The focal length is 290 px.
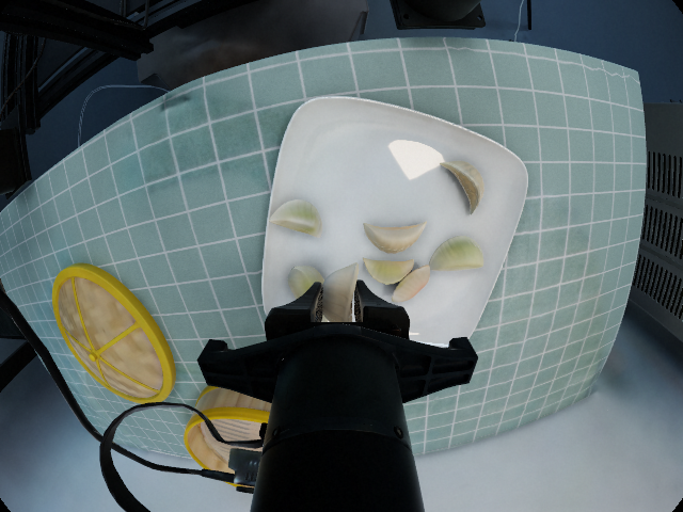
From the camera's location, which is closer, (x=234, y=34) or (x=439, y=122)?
(x=439, y=122)

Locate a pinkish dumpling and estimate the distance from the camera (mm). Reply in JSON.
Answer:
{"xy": [418, 276], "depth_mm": 261}

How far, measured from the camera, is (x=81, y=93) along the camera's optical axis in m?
0.80

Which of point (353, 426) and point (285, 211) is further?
point (285, 211)

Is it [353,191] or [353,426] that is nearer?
[353,426]

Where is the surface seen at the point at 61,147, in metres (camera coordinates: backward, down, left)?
(-0.886, -0.545, 1.410)

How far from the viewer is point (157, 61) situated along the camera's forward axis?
1.960 ft

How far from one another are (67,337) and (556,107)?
0.78 metres

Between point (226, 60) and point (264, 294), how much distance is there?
0.71 m

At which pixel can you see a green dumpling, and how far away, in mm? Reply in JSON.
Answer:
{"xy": [453, 251], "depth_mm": 255}

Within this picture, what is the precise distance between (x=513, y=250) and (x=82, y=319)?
22.38 inches

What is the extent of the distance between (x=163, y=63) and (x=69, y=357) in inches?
31.69

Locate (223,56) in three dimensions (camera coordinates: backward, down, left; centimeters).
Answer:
(-61.0, -54.6, 32.2)

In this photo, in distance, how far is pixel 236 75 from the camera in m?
0.22

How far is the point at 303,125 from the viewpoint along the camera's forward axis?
0.727 ft

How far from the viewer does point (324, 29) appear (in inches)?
23.25

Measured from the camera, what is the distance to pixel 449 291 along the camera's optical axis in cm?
29.2

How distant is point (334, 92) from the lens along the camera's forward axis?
22.8 centimetres

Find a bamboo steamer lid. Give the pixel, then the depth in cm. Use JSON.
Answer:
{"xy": [107, 339], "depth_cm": 29.7}

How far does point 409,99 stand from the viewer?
230 millimetres

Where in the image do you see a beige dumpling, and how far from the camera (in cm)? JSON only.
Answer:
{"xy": [407, 234], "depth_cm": 24.4}
